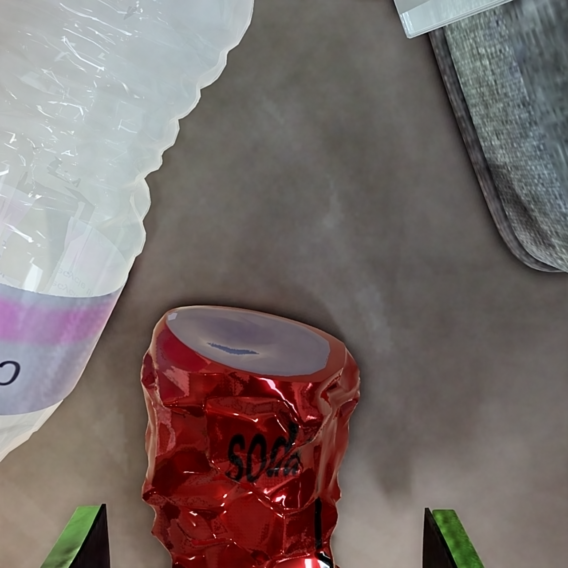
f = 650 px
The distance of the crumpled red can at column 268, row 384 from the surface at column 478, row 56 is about 86 mm.
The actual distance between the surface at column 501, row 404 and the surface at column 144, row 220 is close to 117 mm.
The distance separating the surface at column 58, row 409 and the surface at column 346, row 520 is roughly 96 mm.
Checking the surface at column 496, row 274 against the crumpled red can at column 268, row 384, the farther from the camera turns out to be the surface at column 496, row 274.
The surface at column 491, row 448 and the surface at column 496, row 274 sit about 56 mm from each other.
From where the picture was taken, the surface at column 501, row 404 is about 196 mm away.
